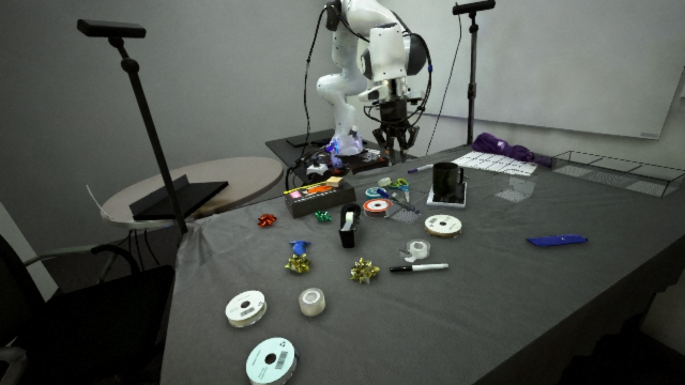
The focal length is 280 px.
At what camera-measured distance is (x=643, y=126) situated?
3.118 feet

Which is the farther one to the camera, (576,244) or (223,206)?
(223,206)

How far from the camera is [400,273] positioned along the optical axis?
662mm

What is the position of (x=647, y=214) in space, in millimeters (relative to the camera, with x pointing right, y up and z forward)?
(847, -61, 768)

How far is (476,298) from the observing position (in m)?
0.567

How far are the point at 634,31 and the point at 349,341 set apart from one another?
1313 millimetres

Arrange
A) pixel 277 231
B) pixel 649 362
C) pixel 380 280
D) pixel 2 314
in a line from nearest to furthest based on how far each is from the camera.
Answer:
pixel 380 280
pixel 277 231
pixel 2 314
pixel 649 362

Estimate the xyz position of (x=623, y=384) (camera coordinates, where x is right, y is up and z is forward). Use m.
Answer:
(1.045, -0.715, 1.027)

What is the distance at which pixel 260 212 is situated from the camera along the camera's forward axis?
105.5 cm

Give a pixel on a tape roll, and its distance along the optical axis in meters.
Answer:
(414, 248), 0.707 meters

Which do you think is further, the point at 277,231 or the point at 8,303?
the point at 8,303

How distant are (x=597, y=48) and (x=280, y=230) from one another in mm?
1310

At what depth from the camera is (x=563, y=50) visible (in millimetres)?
1103

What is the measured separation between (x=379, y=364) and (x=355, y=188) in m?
0.762

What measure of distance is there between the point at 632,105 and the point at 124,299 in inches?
78.63

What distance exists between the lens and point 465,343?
482mm

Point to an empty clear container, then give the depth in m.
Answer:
[507, 189], 0.904 m

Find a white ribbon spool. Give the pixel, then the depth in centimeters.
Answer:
[435, 229], 78.0 centimeters

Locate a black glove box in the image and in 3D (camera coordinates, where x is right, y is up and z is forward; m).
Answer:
(294, 198), at (-0.172, -0.021, 0.995)

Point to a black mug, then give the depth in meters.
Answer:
[448,175], 0.913 meters

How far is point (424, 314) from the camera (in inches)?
21.44

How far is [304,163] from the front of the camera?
5.051ft
